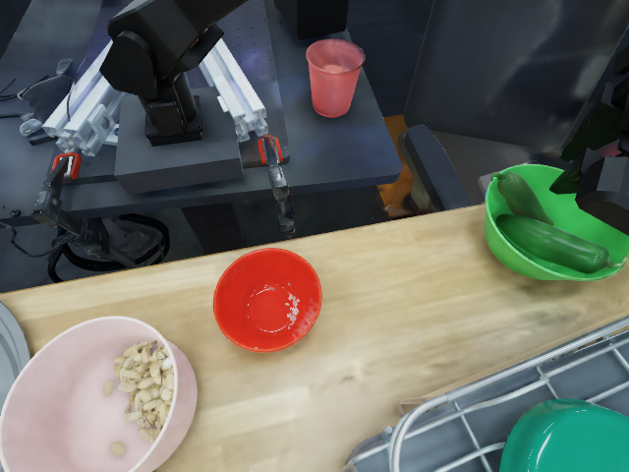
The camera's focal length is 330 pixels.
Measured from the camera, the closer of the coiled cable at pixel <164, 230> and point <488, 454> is point <488, 454>.
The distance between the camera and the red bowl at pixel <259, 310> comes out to 378 millimetres.
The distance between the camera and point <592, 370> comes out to 325 millimetres.
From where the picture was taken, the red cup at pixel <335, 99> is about 473 millimetres away.
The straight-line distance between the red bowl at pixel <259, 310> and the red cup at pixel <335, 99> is 309 millimetres.
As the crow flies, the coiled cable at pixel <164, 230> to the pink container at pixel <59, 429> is 314 millimetres.
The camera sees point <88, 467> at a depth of 290 millimetres.
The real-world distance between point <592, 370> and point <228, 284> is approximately 374 millimetres.
